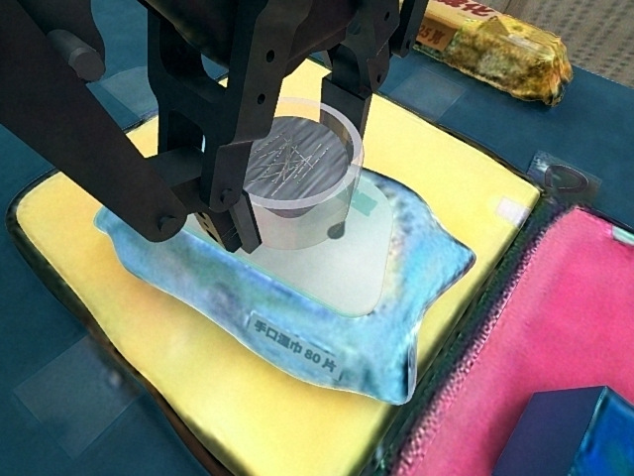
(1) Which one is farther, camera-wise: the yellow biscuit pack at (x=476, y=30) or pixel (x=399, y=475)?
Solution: yellow biscuit pack at (x=476, y=30)
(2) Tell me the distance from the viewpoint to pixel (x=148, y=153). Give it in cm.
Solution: 25
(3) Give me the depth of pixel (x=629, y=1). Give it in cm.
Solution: 60
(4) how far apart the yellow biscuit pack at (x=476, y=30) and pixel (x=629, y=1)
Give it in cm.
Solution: 60
